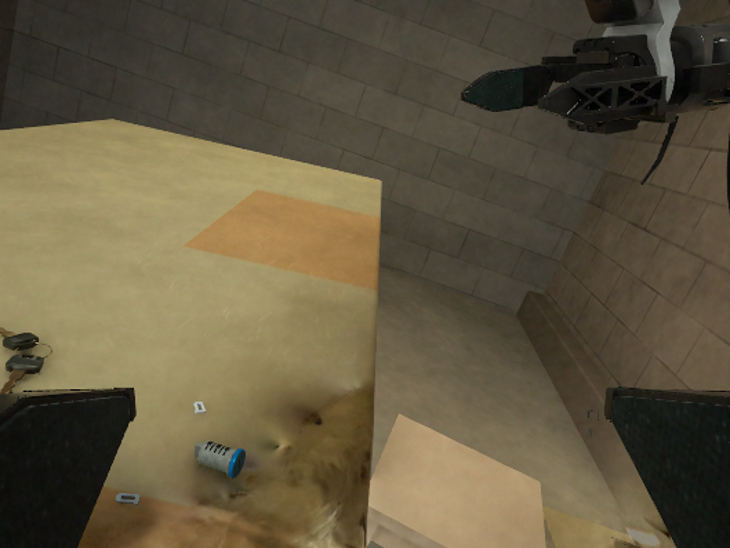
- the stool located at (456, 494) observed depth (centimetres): 90
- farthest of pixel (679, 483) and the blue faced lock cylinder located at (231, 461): blue faced lock cylinder located at (231, 461)
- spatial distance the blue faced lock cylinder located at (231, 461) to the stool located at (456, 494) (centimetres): 69
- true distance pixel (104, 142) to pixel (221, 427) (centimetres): 96
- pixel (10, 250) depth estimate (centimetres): 52
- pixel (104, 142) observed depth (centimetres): 111
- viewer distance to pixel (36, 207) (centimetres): 65
